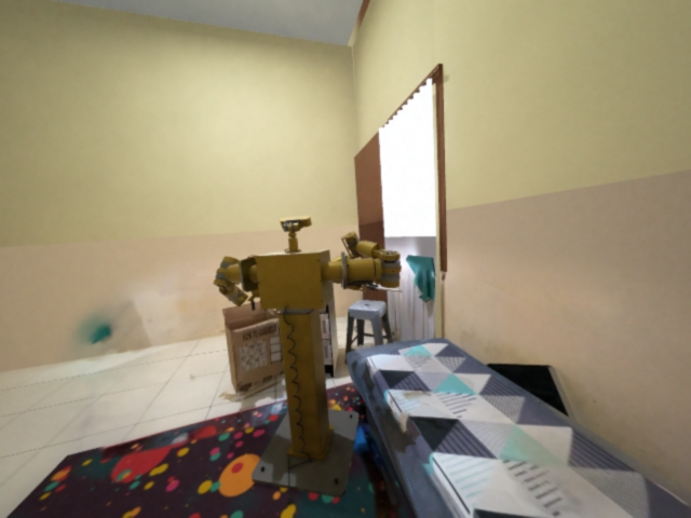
what is the distance from camera to the point at column 279, row 471 minus the distance to the blue-grey bedding at column 422, row 482 Answer: 38.1 cm
what is the distance from camera to the grey plastic stool at column 362, row 313 minus the distance to the point at column 543, row 395 Answer: 92.1 cm
what is the distance from camera to the point at column 320, row 464 minus the distance to the point at column 429, row 444 Answer: 33.5 cm
what is the distance from camera to the point at column 333, row 452 minus the distance to the point at column 469, row 427 Answer: 34.2 cm
Estimate the distance from the camera to the point at column 639, row 479. Answer: 59.9 cm
How far off is the grey plastic stool at column 362, row 313 from the blue-grey bedding at column 422, row 482? Answer: 120.6 cm
How far is the point at column 429, row 444 located from the point at column 320, row 464? Answer: 63.4 cm
